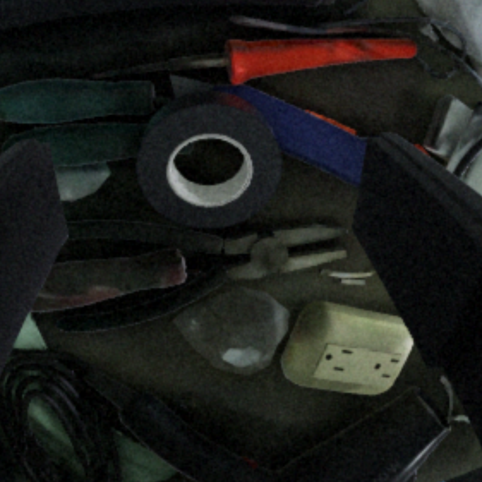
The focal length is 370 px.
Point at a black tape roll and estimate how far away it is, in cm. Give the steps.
Pixel: (203, 206)
Endpoints: (137, 159), (281, 159)
Span in the image = 281 − 137 = 144 px
Actual span ≈ 7.7 cm
Depth = focal length × actual span / span in the image = 370 × 7.7 / 144 = 19.8 cm
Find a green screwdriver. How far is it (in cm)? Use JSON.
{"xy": [43, 100], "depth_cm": 20.3}
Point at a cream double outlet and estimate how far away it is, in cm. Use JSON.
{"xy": [378, 357], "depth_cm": 22.7}
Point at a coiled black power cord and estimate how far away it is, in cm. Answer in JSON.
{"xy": [30, 362], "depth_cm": 23.5}
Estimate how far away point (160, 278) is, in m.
0.224
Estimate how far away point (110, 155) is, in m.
0.215
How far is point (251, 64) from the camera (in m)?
0.205
